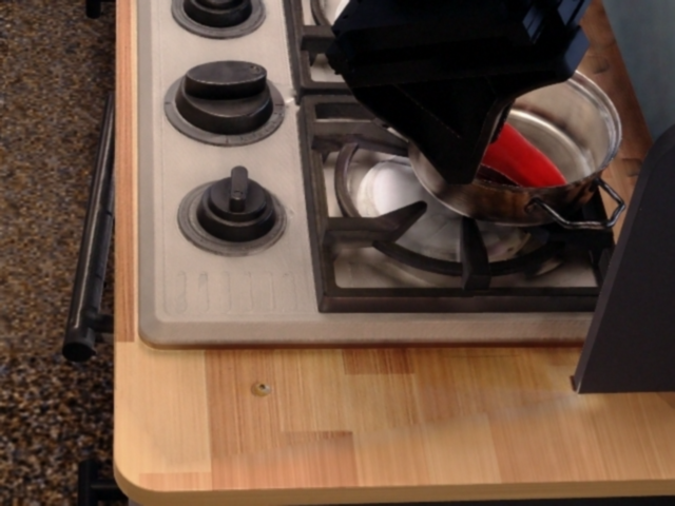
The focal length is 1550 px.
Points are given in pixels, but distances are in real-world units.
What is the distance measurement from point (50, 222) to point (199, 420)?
2.809ft

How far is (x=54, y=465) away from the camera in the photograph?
1.263 meters

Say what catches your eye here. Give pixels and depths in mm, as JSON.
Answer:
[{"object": "stove knob", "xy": [223, 218], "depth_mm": 689}]

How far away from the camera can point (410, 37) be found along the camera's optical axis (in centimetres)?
56.6

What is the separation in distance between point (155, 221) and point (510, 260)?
0.160 metres

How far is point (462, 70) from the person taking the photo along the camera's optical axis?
1.862ft

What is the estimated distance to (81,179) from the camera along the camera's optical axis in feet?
4.942

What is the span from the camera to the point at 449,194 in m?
0.683

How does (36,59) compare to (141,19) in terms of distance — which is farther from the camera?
(36,59)

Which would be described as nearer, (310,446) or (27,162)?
(310,446)

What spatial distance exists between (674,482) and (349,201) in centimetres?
18.8

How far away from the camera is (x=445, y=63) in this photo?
0.575m

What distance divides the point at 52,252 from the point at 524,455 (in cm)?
86.8

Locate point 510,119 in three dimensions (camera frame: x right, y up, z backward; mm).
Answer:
(83, 64, -743)

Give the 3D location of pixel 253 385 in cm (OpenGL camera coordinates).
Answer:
(-3.5, -5.6, -65.3)

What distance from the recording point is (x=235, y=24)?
2.636ft

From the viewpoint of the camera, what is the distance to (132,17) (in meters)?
0.825

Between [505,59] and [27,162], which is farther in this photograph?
[27,162]
